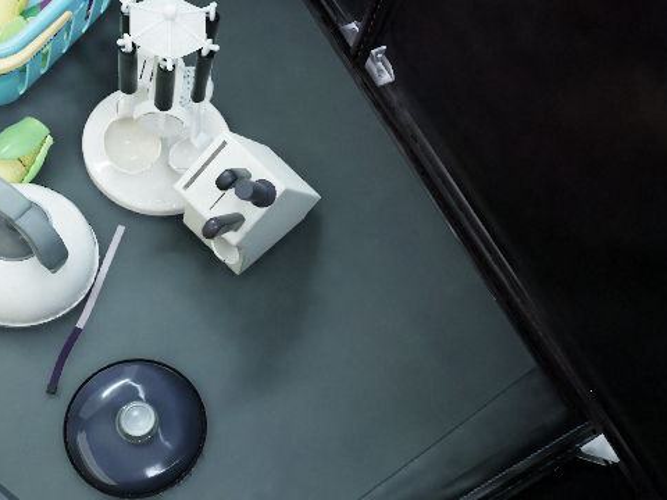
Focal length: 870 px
- range to point (503, 240): 33.2 inches
- the toy ladle near (124, 138) / point (651, 146) distance: 17.6 inches
- depth of the toy ladle near (124, 138): 30.8 inches
- the pot lid near (127, 406) depth: 27.6 inches
- measured depth of point (471, 200): 34.1 inches
- depth to point (352, 118): 35.2 inches
